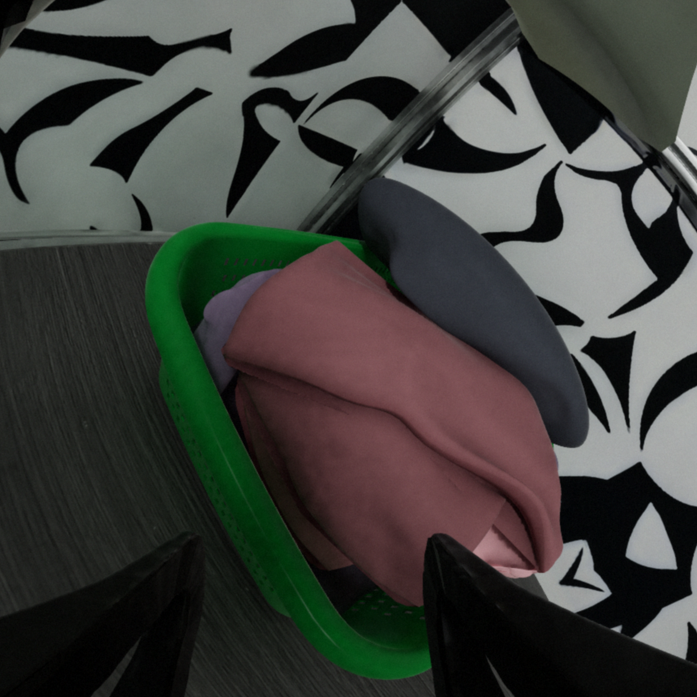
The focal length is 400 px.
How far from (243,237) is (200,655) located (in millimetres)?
238

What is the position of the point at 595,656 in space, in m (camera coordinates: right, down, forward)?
(0.031, 0.038, 0.032)

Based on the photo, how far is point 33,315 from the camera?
0.197 meters

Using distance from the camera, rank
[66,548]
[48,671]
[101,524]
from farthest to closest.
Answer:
[101,524]
[66,548]
[48,671]

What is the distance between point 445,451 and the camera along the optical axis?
0.562ft

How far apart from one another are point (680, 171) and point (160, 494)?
512 mm

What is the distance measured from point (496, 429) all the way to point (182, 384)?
15.1 centimetres

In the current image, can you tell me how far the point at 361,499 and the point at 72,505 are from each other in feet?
0.493

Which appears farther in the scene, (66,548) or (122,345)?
(122,345)

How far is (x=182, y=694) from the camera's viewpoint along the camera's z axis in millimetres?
60

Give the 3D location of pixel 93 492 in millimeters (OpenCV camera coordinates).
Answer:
(-136, 78, 173)

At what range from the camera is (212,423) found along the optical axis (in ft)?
0.466

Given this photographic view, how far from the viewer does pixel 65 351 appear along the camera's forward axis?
0.666 ft

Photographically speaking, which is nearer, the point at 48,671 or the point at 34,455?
the point at 48,671

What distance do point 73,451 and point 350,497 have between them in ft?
0.504

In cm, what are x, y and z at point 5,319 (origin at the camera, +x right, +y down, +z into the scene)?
(-21.2, -1.9, 18.1)

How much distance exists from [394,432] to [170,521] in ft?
0.449

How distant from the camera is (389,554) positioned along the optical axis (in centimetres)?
14.5

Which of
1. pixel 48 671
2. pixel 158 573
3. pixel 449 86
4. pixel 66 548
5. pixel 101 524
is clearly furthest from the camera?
pixel 449 86

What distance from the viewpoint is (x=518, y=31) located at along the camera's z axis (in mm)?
327

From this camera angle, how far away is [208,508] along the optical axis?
0.215 meters

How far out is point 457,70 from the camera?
1.254 ft

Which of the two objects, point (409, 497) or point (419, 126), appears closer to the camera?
point (409, 497)
